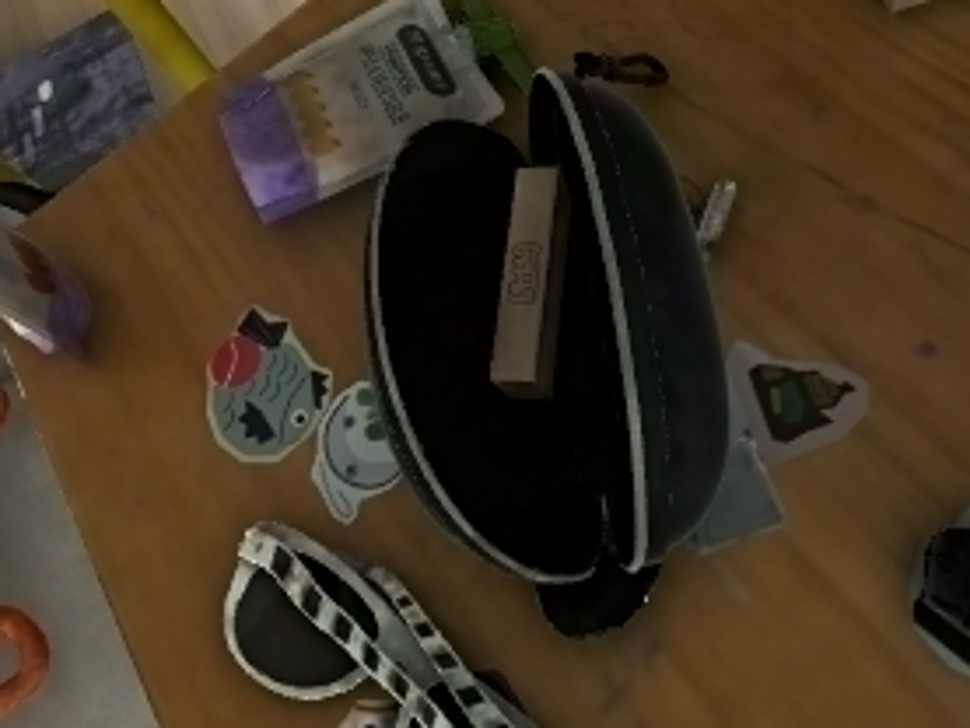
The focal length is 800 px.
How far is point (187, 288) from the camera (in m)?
0.341
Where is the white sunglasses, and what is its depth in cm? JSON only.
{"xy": [313, 593], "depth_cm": 24.2}
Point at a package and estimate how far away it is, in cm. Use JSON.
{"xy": [351, 113], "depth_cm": 32.6}
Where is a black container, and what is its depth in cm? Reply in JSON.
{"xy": [663, 393], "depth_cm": 19.4}
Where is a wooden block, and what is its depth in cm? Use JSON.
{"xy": [544, 201], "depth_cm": 26.8}
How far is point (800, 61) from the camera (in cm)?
30.3
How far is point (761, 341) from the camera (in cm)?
26.3
